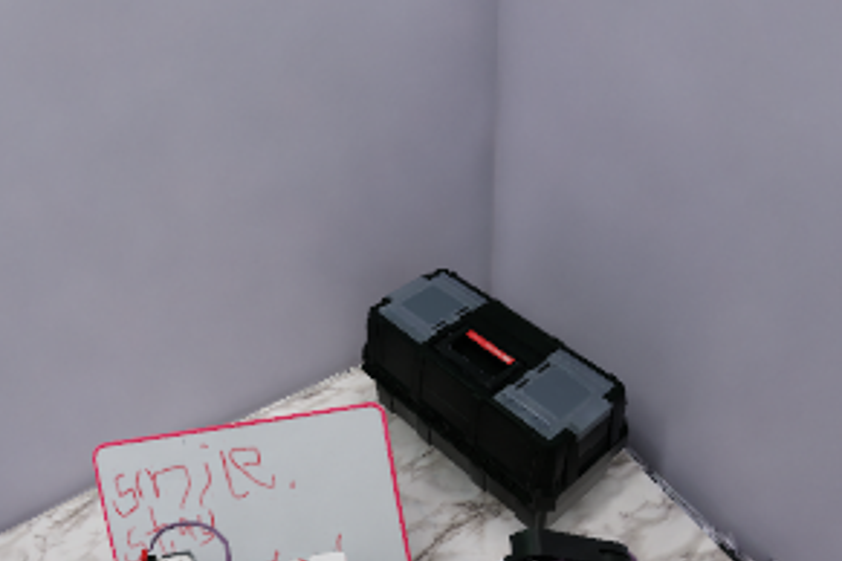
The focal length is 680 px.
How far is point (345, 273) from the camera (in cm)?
113.0
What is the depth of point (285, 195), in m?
0.97
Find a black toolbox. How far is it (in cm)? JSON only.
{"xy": [504, 397], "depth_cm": 93.3}
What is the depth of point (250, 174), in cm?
91.1
